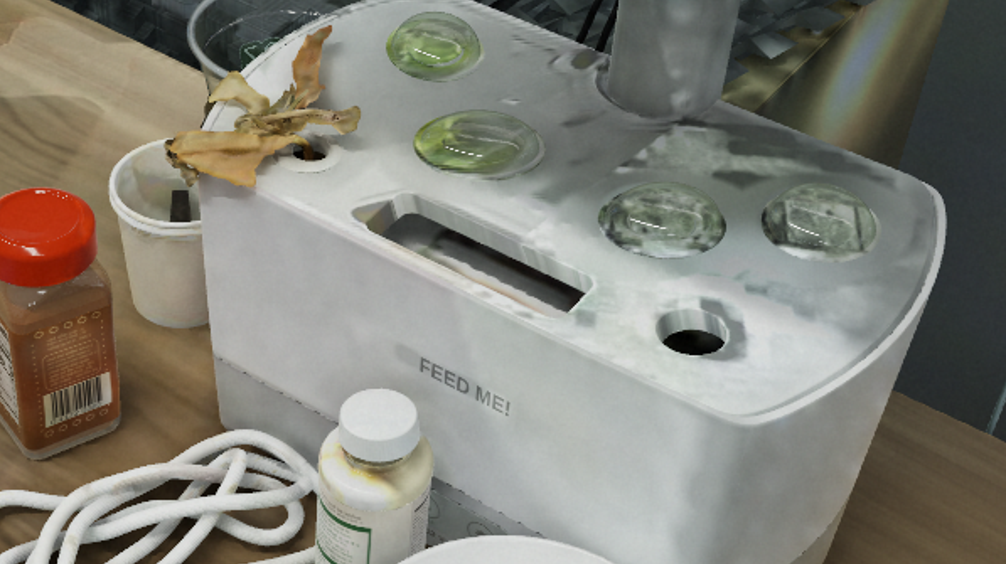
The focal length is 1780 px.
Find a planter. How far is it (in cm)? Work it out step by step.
Location: (536, 79)
Endpoints: (246, 67), (898, 325)
Size in pixels = sqrt((898 - 246)^2 + (325 - 67)^2) = 701 px
Physical size: about 26.0 cm
Depth = focal length * physical size / size in pixels = 1780 * 26.0 / 701 = 66.0 cm
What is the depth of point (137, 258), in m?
0.765
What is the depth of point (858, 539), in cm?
70.4
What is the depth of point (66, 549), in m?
0.661
